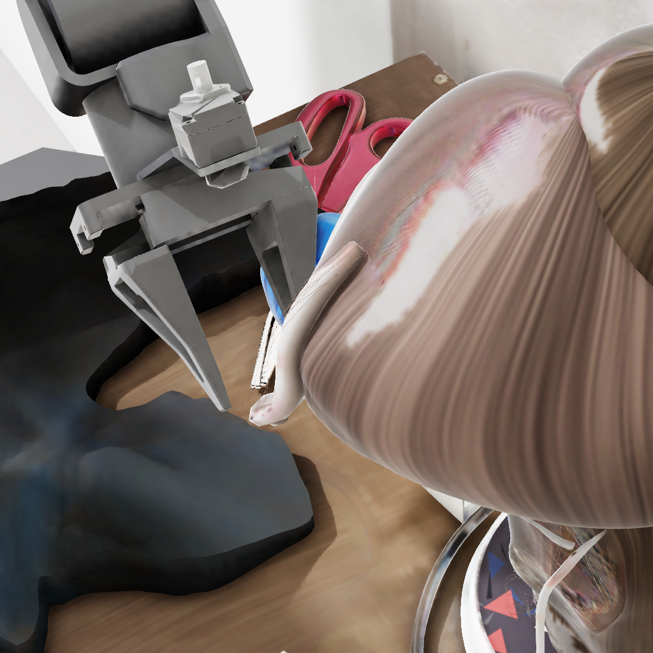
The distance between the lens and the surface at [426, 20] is 105 centimetres.
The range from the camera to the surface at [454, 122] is 46 centimetres.
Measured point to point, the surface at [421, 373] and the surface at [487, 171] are 6 centimetres apart.
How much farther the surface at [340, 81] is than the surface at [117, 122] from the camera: 54 centimetres.
